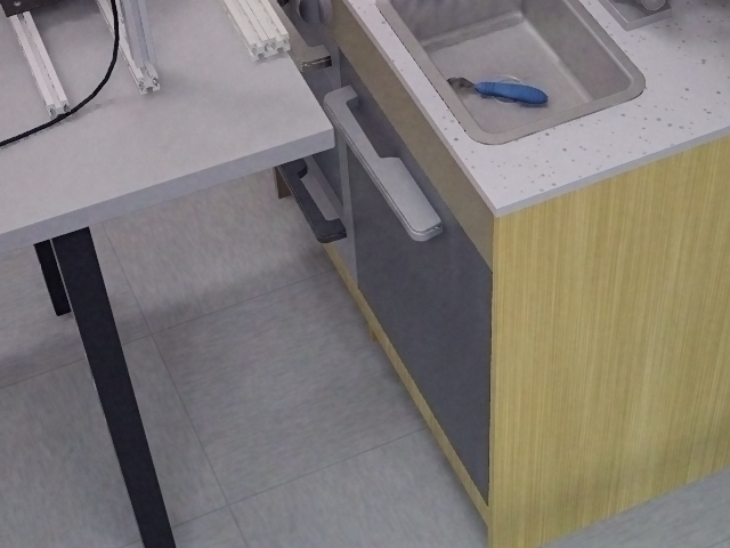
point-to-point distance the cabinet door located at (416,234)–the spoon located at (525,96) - 0.18 m.
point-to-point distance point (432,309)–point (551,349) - 0.17 m.
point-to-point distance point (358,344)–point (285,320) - 0.11 m.
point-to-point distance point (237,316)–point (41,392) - 0.28 m.
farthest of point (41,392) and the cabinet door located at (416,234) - Point (41,392).
